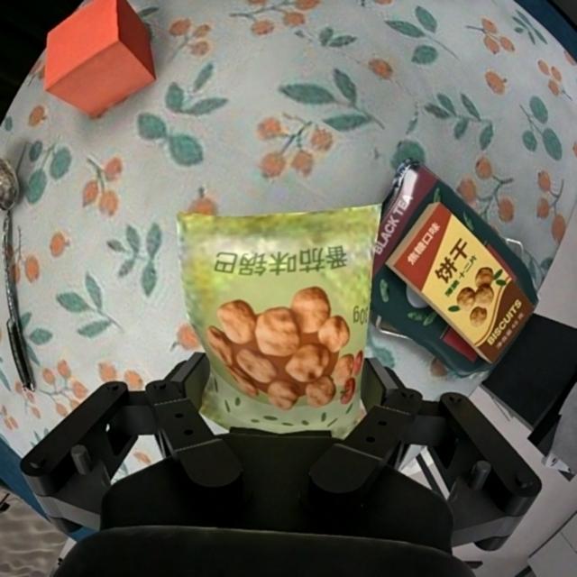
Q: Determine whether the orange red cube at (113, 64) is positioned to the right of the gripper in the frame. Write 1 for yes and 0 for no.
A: 0
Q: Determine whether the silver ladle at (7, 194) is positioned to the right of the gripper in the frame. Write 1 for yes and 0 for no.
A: 0
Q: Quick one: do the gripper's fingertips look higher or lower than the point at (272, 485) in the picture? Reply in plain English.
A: In the picture, the gripper's fingertips appear higher than the point at (272, 485).
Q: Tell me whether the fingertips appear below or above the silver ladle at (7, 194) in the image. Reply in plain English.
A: The fingertips appear below the silver ladle at (7, 194) in the image.
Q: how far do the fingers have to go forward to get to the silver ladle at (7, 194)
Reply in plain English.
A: Looking down the gripper's axis, the fingertips are behind the silver ladle at (7, 194) by 7.3 centimetres.
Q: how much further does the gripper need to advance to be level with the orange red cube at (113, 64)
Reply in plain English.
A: The approach-axis offset between the TCP and the orange red cube at (113, 64) is 2.7 centimetres.
